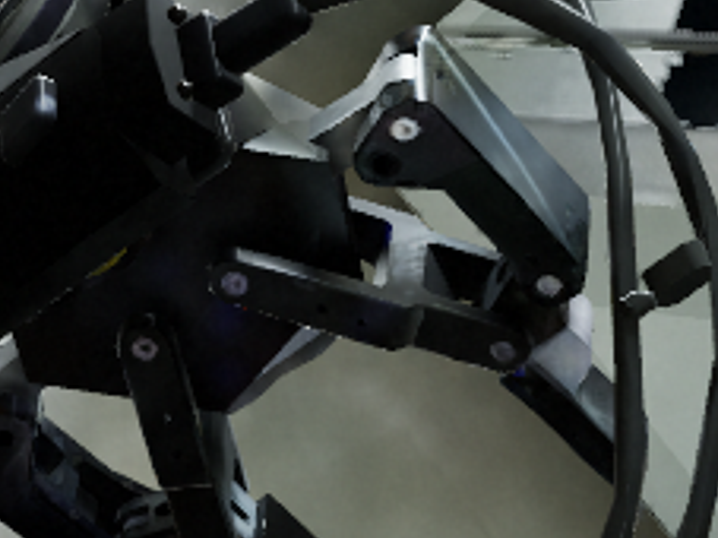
Say the depth of the spot at pixel (425, 68). Use m. Reply in plain English. -> In this image, the depth of the spot at pixel (425, 68) is roughly 1.55m.
Is it more than 2m from the camera to the spot at pixel (292, 1)? -> No.
What is the depth value of the spot at pixel (624, 362) in m? Reply in plain English. -> The spot at pixel (624, 362) lies at roughly 1.42m from the camera.
Compared with the spot at pixel (371, 406), is the spot at pixel (207, 267) farther from the camera? -> No.
Which is further into the scene, the spot at pixel (697, 375) or the spot at pixel (634, 488)? Reply in plain English. -> Looking at the spot at pixel (697, 375) and the spot at pixel (634, 488), the one further back is the spot at pixel (697, 375).
